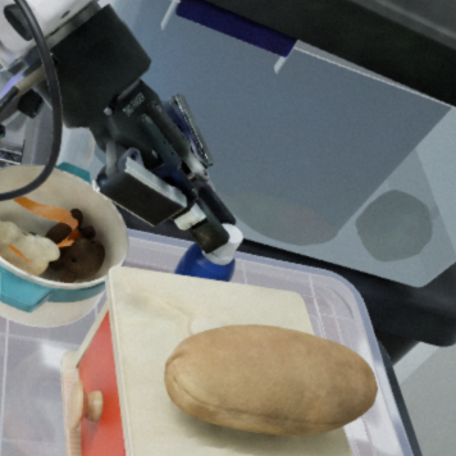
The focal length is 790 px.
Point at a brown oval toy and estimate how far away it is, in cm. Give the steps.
Location: (278, 365)
Endpoints: (263, 432), (278, 326)
Apparent size = sqrt((278 - 263)^2 + (432 - 326)^2) = 107 px
Real size: about 6.1 cm
Distance = focal length * real size / apparent size = 790 * 6.1 / 107 = 45.0 cm
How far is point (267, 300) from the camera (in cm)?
55.2
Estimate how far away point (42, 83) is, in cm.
50.6
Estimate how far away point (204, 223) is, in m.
0.555
